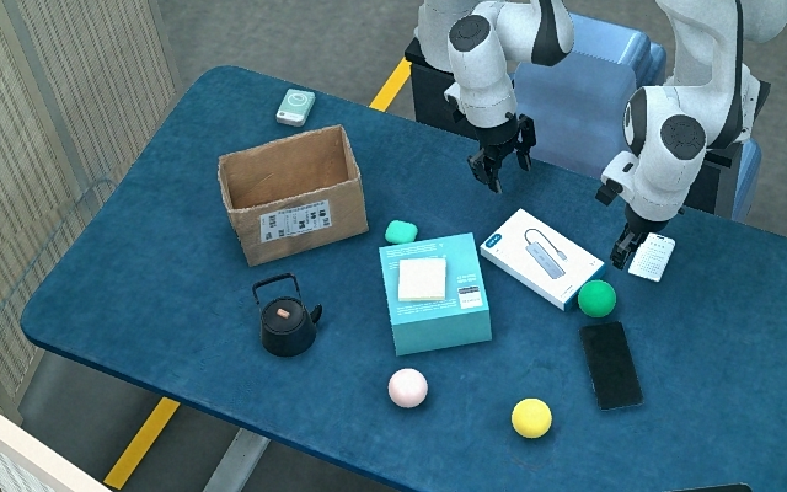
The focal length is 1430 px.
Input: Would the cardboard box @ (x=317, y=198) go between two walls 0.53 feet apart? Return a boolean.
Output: False
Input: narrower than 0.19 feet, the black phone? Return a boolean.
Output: False
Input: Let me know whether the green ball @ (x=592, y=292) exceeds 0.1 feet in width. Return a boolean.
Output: True
